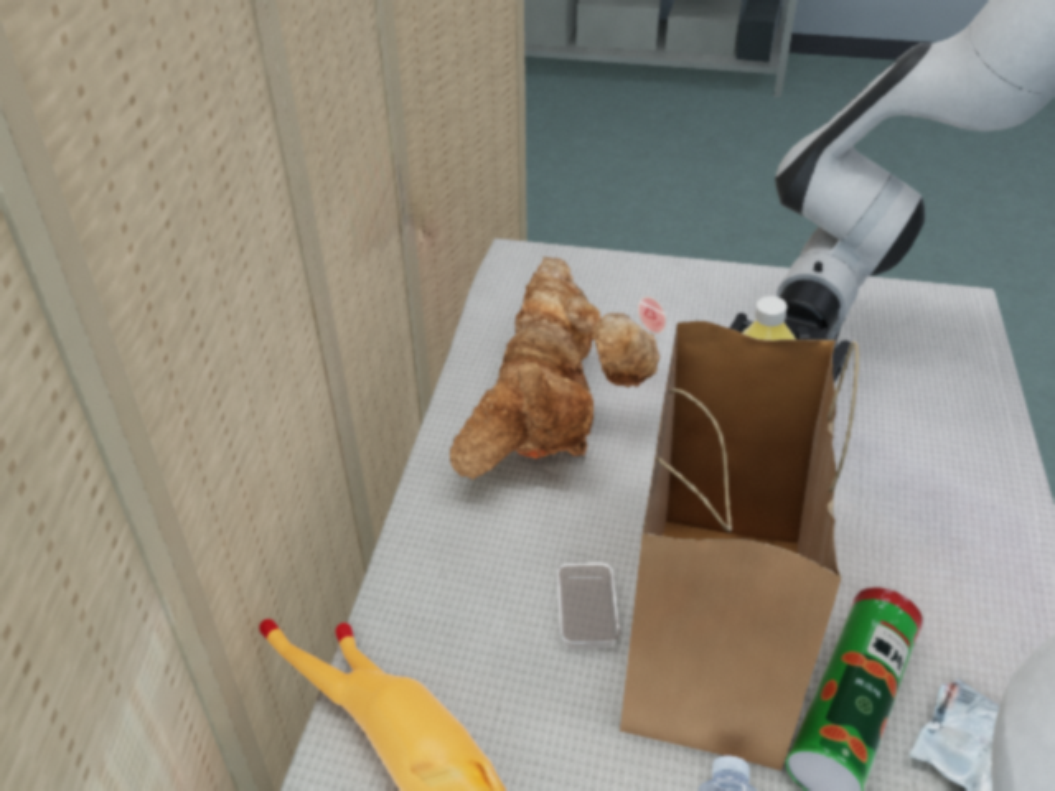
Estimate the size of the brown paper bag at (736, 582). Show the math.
Real size ≈ 38.6 cm
Edge pixels: (714, 752), (770, 339)
Apparent size = sqrt((770 - 714)^2 + (752 - 339)^2) = 417 px
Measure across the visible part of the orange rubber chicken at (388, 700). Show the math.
Real size ≈ 6.3 cm
Edge pixels: (360, 726), (413, 679)
Apparent size = sqrt((413 - 360)^2 + (726 - 679)^2) = 71 px
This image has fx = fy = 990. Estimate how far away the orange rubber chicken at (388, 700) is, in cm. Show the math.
Depth = focal length * real size / apparent size = 990 * 6.3 / 71 = 87.8 cm
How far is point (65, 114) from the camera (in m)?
0.619
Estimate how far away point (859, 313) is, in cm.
145.4
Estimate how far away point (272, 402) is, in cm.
104.8
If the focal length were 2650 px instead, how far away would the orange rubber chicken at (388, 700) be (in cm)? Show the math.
Depth = focal length * real size / apparent size = 2650 * 6.3 / 71 = 235.1 cm
